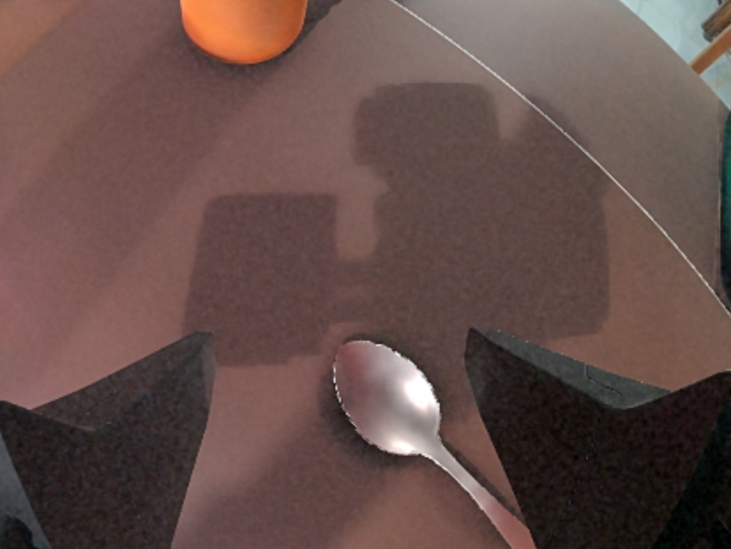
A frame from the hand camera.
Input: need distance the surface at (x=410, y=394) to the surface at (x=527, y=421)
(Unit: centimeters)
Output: 11.4
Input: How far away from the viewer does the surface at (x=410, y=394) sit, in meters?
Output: 0.197
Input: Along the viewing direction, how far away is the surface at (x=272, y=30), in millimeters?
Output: 200
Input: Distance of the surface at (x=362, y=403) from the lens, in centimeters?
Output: 19.1
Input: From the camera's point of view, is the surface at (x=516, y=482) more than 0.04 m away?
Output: Yes.
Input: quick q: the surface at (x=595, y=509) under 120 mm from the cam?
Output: Yes.
